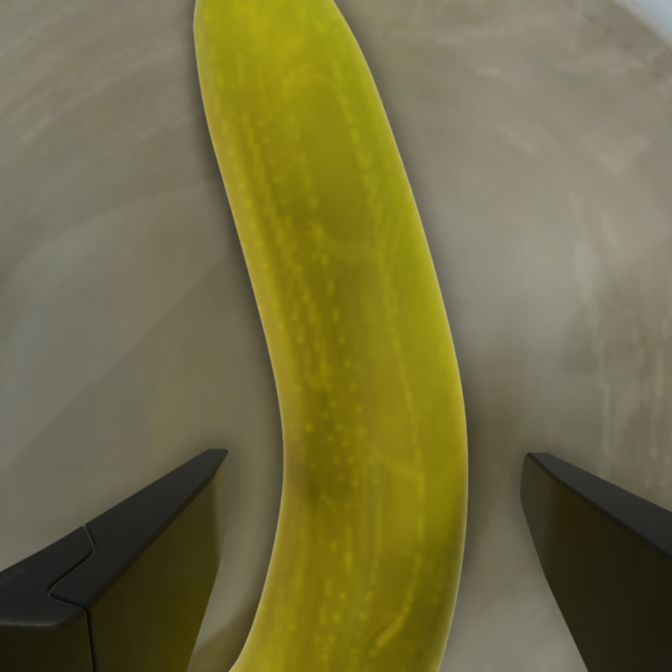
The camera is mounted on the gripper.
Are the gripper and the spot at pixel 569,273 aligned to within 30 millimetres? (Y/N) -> N.
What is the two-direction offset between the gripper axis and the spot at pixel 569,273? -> Right 46 millimetres, up 34 millimetres.
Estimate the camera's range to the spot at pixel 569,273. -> Around 128 millimetres.
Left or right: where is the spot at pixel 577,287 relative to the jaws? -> Right.
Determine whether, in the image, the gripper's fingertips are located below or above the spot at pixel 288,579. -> Above.
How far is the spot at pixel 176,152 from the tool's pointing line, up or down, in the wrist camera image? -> Up 60 millimetres.
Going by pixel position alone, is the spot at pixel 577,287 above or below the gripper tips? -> Above.
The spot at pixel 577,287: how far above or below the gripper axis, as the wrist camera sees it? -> Up 31 millimetres.
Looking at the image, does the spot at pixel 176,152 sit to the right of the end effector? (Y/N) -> N.
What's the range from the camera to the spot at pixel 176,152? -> Around 129 millimetres.
